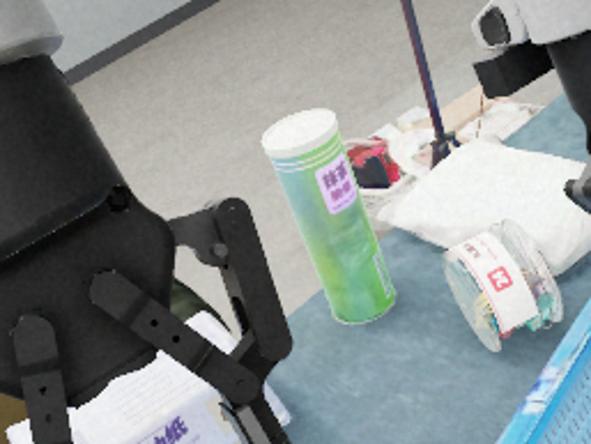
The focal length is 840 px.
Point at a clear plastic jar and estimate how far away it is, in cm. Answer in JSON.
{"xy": [527, 300], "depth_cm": 67.6}
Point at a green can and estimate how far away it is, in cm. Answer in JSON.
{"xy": [366, 286], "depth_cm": 80.4}
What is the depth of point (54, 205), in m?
0.24
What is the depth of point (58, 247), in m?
0.27
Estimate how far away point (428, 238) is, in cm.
87.3
